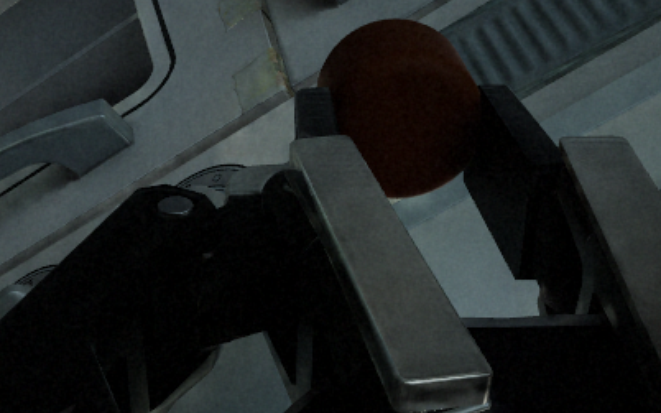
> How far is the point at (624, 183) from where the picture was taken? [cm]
The distance from the camera to the point at (624, 183) is 11.3 centimeters.
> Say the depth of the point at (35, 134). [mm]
In this image, the depth of the point at (35, 134) is roughly 327 millimeters.
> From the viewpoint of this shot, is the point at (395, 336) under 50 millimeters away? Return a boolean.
False
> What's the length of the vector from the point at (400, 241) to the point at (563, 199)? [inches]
A string stretched from the point at (400, 241) to the point at (563, 199) would measure 1.6 inches.
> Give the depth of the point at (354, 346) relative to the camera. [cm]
The camera sees the point at (354, 346) at a depth of 8.9 centimeters.
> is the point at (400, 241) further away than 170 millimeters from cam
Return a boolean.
False
